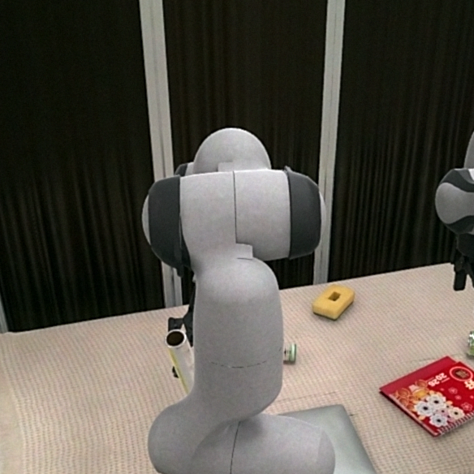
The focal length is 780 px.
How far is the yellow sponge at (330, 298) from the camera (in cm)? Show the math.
Real span ~ 7.4 cm
Edges: (323, 292), (344, 311)
Span in pixels = sqrt((344 - 323)**2 + (311 - 292)**2) = 28 px
Distance = focal length * real span / span in pixels = 780 * 7.4 / 28 = 206.1 cm
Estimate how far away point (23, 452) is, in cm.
154.6
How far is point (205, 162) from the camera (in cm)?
98.3
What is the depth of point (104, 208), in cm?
206.2
